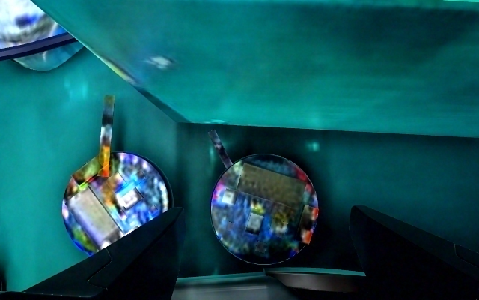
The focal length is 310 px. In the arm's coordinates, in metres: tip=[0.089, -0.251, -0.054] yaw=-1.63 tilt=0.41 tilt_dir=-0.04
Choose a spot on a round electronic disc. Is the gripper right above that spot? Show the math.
Round electronic disc: at (274, 196)
Going straight down, the gripper lands at: (263, 216)
Error right in the image ≈ 0.005 m
Error up in the image ≈ 0.008 m
Image right, in the arm's axes = (cos(yaw), sin(yaw)) = (cos(-1.63), sin(-1.63)) = (-0.059, -0.998)
Image up, in the arm's axes = (-sin(yaw), cos(yaw)) = (0.998, -0.059)
Move = error right × image right + error up × image up = 0.005 × (-0.059, -0.998) + 0.008 × (0.998, -0.059) = (0.008, -0.005) m
Target = tip + move = (0.089, -0.251) + (0.008, -0.005) = (0.097, -0.256) m
Distance to move = √(0.008² + (-0.005)²) = 0.009 m
Lined up (within 0.02 m)? 0.009 < 0.02, so yes
